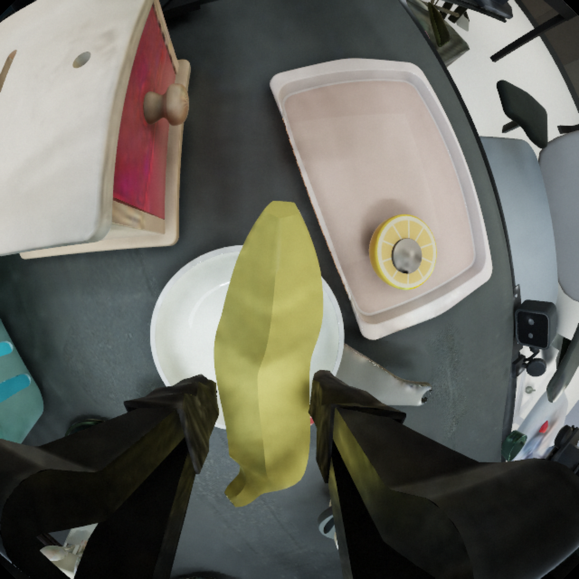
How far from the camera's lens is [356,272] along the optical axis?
7.70 inches

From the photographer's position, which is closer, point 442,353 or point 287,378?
point 287,378

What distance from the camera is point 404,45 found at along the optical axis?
0.179 m

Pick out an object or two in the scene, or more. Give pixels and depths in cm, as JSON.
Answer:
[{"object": "pink toy tray", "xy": [365, 130], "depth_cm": 18.3}]

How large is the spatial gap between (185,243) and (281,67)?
15.9 cm

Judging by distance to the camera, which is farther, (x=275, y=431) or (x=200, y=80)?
(x=200, y=80)

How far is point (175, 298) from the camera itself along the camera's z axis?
0.166 meters

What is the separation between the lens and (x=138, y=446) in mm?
40

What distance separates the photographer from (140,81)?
0.304ft

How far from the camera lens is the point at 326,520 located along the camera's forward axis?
0.569 feet

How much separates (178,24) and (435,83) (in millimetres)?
246

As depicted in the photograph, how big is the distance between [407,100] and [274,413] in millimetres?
253

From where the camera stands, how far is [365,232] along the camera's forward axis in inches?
7.59

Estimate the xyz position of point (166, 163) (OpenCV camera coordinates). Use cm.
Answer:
(-8.2, -8.4, 15.6)

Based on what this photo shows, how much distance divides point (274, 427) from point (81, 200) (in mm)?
92

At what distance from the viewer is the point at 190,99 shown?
0.533ft

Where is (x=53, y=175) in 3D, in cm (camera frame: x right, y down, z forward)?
(-7.9, -3.8, 6.2)
